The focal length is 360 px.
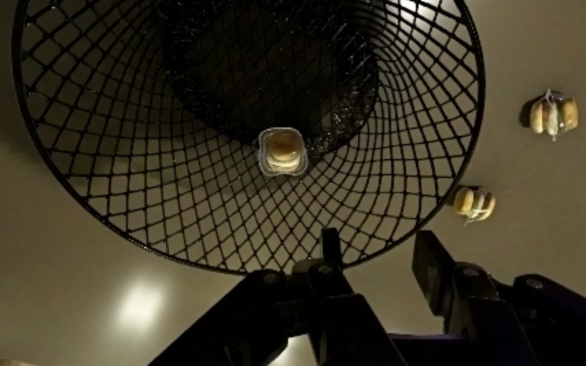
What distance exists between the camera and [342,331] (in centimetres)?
8.3

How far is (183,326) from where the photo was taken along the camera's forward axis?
1.304 feet

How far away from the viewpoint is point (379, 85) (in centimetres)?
25.9

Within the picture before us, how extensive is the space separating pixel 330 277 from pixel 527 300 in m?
0.06

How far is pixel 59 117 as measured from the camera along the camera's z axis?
0.902 feet

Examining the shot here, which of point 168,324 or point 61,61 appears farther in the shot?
point 168,324

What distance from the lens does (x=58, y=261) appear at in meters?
0.34

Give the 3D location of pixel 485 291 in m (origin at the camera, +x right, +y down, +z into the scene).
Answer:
(0.061, 0.034, 0.106)

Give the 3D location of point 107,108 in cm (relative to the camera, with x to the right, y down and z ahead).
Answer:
(-13.1, -5.1, 27.2)

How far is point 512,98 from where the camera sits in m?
0.27

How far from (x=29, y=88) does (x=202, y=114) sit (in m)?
0.12

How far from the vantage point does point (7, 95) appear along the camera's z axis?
0.875 feet

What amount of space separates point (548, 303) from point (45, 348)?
1.630ft

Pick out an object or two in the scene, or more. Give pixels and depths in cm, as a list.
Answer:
- black mesh basket (464, 19): 14.1 cm
- packaged hamburger (485, 200): 28.8 cm
- hamburger toy (273, 151): 25.5 cm

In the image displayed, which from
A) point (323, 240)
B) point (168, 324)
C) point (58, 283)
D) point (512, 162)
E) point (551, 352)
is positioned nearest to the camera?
point (551, 352)

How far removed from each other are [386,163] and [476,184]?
8.7 cm

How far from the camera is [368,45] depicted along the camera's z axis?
248 mm

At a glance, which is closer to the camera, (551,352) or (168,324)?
(551,352)
